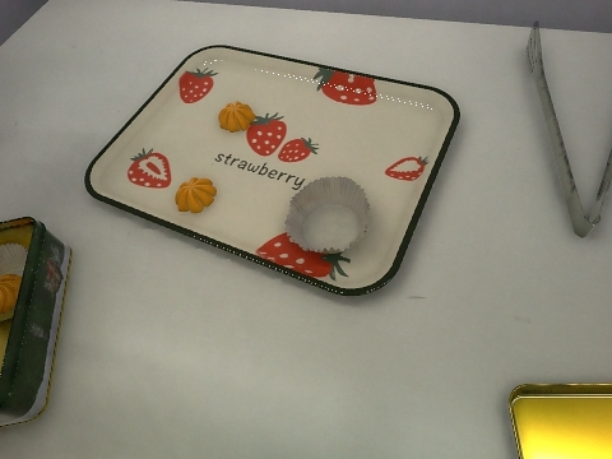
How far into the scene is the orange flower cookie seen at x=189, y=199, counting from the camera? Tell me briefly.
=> I'd estimate 43.0cm.
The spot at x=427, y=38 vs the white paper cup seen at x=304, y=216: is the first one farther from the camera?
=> Yes
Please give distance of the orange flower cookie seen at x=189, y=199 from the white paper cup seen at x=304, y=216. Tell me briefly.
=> About 11.9cm, straight-line.
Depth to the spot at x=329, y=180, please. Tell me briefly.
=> I'd estimate 40.4cm.
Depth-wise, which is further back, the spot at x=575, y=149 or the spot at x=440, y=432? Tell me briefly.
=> The more distant is the spot at x=575, y=149.
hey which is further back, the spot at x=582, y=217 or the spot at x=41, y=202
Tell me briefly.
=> It's the spot at x=41, y=202.
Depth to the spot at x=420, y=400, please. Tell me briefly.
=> 32.0cm, roughly.
